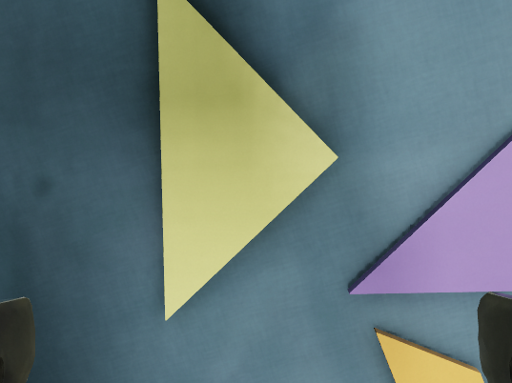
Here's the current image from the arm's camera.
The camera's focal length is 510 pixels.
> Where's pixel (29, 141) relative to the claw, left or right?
For pixel (29, 141), it's left.
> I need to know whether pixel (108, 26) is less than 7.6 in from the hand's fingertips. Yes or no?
yes
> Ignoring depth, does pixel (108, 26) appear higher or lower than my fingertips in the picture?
In the picture, pixel (108, 26) appears higher than the fingertips.
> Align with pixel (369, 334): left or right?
It's right for pixel (369, 334).
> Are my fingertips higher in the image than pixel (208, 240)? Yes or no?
No.
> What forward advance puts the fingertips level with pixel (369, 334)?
2.9 in ahead.
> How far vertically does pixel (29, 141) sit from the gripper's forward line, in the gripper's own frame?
Should be 1.0 in up.
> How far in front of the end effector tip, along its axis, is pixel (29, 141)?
3.1 in from the fingertips.
